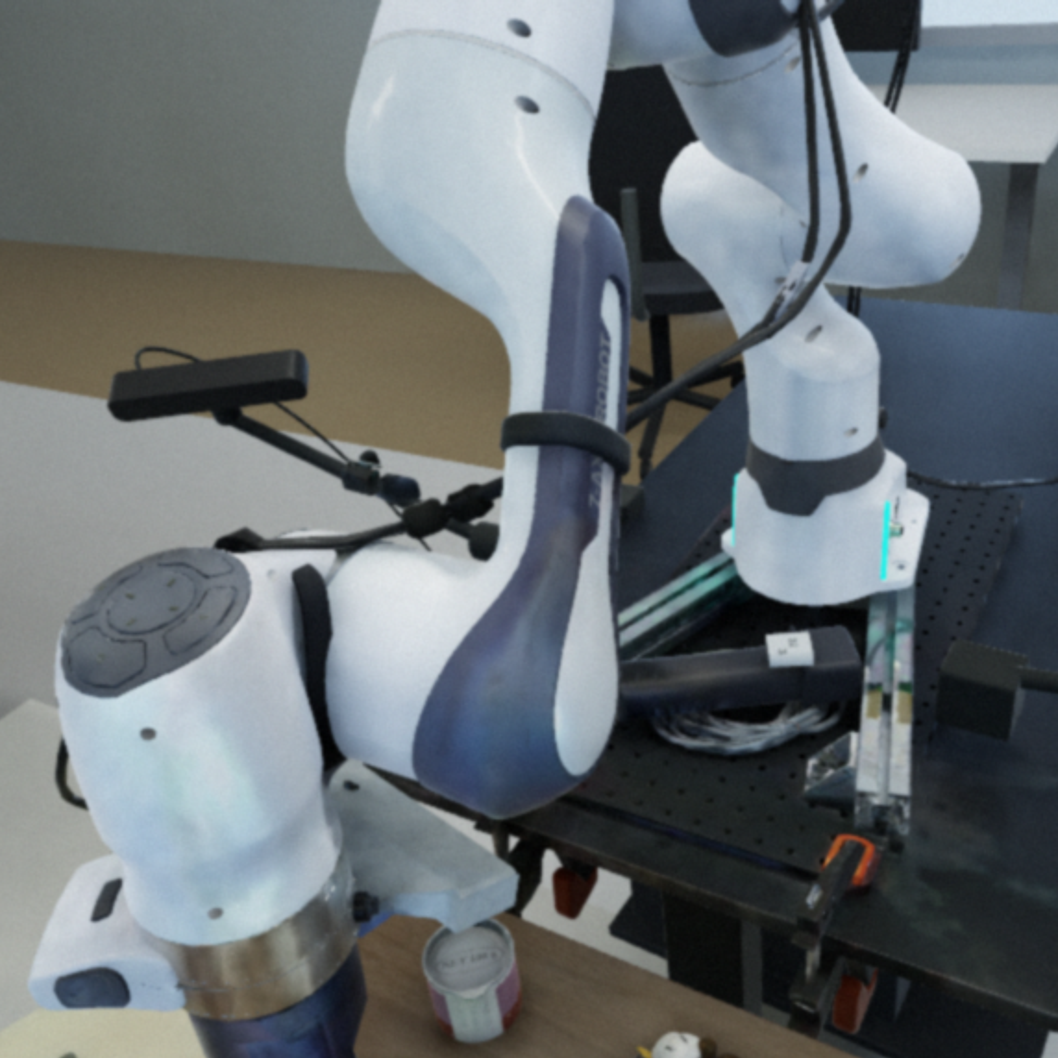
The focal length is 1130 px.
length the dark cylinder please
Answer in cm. 20.5
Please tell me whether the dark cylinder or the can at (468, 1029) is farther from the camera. dark cylinder
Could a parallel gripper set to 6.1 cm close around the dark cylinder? No.
